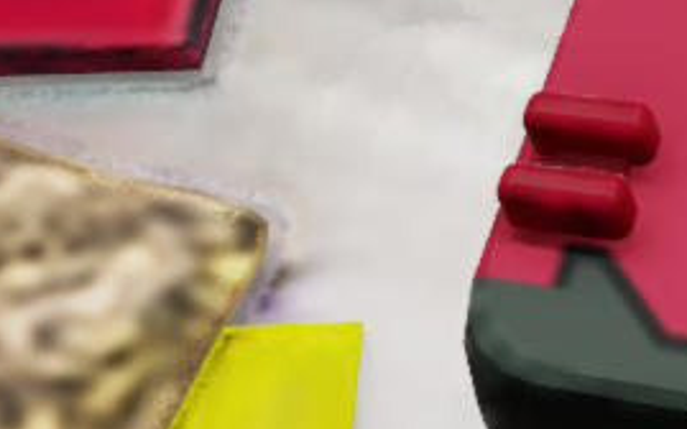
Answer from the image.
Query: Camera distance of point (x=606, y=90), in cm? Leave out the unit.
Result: 16.9
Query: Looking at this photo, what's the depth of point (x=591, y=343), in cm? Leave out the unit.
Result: 15.4
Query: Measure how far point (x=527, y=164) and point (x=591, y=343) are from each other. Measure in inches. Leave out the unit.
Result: 0.7
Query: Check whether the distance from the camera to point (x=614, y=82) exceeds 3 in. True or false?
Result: True
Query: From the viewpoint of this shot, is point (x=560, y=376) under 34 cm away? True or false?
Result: True
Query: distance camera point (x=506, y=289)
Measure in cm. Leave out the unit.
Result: 16.0
